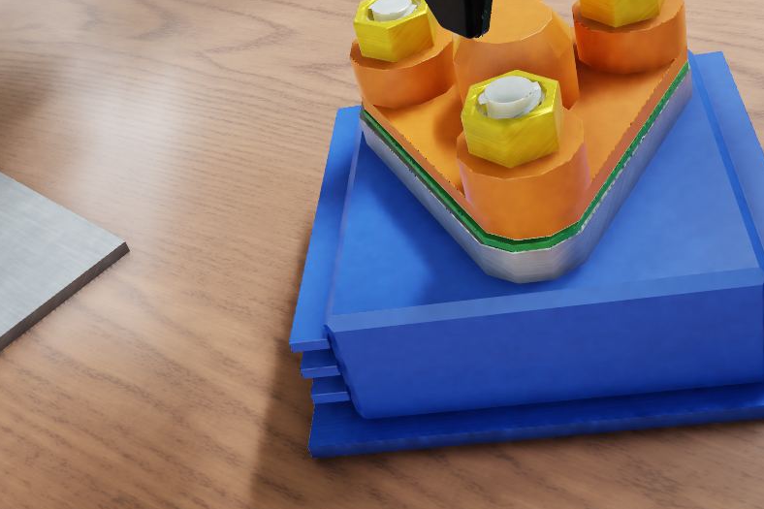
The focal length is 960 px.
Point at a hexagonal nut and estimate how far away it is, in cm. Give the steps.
Location: (493, 139)
Endpoints: (464, 129), (563, 107)
Size in the image = √((563 - 464)² + (129 - 107)²) = 101 px
True size ≈ 3.3 cm
Distance from the camera = focal length · true size / size in the image = 960 · 3.3 / 101 = 31.4 cm
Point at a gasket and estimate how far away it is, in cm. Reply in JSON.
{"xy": [546, 243], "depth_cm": 31.1}
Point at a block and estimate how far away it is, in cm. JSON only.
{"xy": [656, 266], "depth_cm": 31.5}
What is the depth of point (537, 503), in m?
0.320
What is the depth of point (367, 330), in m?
0.326
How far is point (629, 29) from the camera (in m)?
0.356
